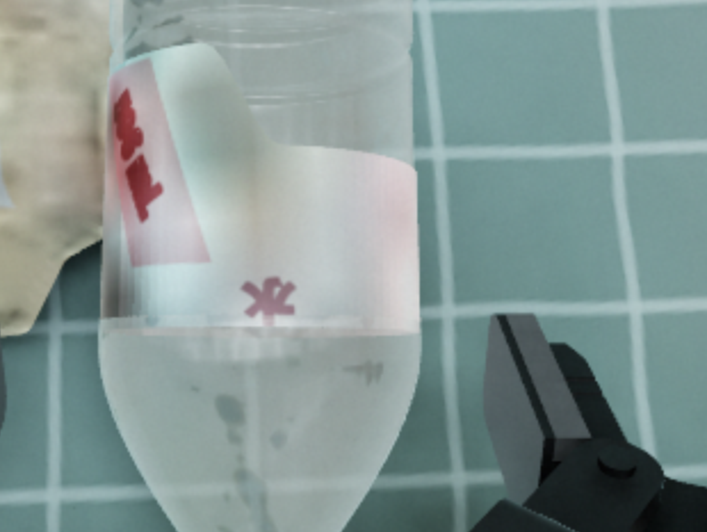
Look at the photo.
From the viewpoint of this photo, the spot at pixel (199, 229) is 18.6 centimeters away.
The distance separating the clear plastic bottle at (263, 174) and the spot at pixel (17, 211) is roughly 6.8 centimeters.
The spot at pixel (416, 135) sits 25.6 centimeters from the camera.
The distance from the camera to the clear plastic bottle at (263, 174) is 18.6 centimeters.
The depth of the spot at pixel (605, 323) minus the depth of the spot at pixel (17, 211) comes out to 3.3 centimeters.
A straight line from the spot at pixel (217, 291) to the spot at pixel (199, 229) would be 1.2 centimeters long.
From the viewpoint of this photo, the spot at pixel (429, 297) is 25.3 centimeters away.
